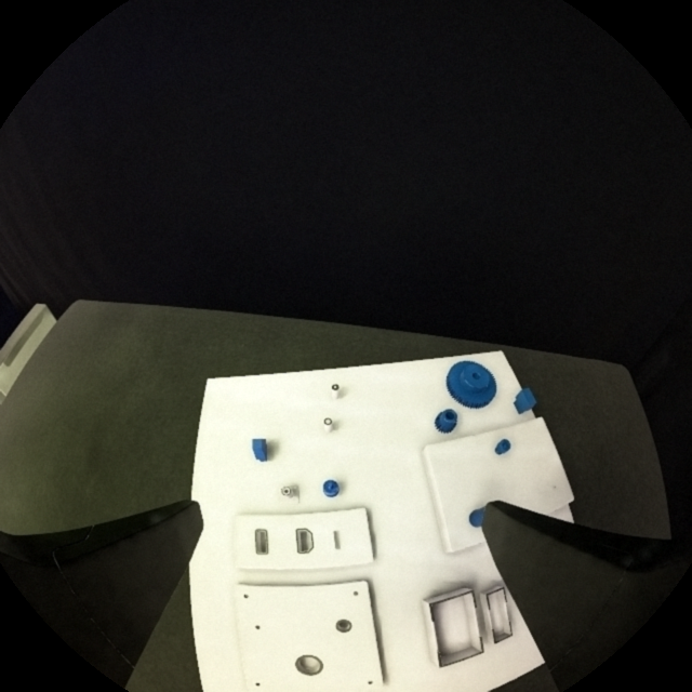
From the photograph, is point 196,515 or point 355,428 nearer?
point 196,515

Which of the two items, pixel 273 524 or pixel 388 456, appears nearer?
pixel 273 524

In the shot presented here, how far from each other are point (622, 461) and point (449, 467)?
0.278m

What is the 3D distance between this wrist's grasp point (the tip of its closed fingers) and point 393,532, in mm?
179

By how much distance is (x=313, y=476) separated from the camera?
0.789ft

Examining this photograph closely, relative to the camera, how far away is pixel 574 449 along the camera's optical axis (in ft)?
0.810

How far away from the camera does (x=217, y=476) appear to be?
0.768 ft

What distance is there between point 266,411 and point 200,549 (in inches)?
6.31

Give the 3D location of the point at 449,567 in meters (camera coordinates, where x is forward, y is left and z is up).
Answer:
(0.179, -0.089, -0.191)

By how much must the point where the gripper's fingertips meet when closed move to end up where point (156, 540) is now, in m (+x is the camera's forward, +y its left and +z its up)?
(-0.023, 0.044, 0.006)

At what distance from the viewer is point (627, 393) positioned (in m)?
0.291

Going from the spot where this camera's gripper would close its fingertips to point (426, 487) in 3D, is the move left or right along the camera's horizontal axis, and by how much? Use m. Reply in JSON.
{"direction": "right", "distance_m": 0.076}

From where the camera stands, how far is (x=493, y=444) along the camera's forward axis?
0.796 feet

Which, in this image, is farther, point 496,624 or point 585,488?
point 585,488

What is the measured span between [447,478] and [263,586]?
7.33 inches

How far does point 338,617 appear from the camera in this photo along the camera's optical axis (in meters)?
0.147

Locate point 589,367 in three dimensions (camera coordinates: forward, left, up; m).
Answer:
(0.329, -0.388, -0.034)

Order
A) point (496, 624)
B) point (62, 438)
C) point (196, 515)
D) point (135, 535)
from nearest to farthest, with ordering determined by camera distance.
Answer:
1. point (135, 535)
2. point (196, 515)
3. point (496, 624)
4. point (62, 438)

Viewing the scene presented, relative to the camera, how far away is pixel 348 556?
185 millimetres

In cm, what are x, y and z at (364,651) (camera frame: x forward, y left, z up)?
(12.5, -1.5, -23.9)

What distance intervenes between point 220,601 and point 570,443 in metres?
0.408

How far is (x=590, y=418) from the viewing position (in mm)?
271

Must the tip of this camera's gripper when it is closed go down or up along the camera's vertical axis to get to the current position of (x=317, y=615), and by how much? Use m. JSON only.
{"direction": "down", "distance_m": 0.160}

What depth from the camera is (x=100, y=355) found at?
0.338 m

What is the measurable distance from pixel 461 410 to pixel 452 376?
4.0cm

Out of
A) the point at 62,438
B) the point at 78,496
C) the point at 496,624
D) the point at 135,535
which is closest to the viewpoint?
the point at 135,535

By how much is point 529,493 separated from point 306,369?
0.921ft
